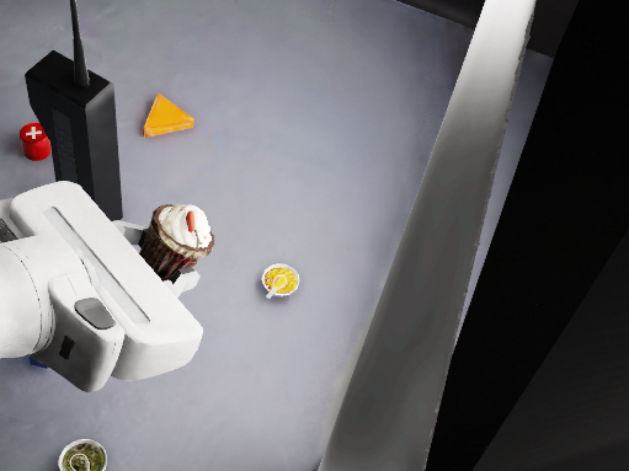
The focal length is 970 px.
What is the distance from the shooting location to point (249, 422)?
0.936 meters

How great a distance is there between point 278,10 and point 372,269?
41.7cm

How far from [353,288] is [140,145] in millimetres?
301

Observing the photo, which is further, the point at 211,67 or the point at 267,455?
the point at 211,67

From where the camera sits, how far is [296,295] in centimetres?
102.9

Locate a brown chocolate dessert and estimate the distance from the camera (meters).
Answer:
[182,240], 0.823 meters

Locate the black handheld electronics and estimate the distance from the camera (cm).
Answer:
(75, 144), 92.5 cm

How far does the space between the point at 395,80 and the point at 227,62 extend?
8.40 inches

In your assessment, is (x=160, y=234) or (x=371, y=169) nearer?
(x=160, y=234)

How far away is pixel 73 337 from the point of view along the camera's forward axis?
724mm

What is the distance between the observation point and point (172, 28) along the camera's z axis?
48.89 inches

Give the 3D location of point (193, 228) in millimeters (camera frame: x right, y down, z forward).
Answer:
(-102, -6, 817)

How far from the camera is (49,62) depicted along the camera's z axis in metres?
0.898

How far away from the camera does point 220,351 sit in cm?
97.8

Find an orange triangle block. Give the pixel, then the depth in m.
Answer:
[159,118], 1.132 m

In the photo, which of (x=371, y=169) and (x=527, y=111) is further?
(x=527, y=111)

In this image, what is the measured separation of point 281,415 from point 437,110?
46.7 cm

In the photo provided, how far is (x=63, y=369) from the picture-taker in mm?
745

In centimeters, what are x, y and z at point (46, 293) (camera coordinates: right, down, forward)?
(-19.9, 4.3, 71.9)

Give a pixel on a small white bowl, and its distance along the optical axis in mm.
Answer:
(94, 463), 874 mm

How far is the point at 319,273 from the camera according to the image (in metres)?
1.049
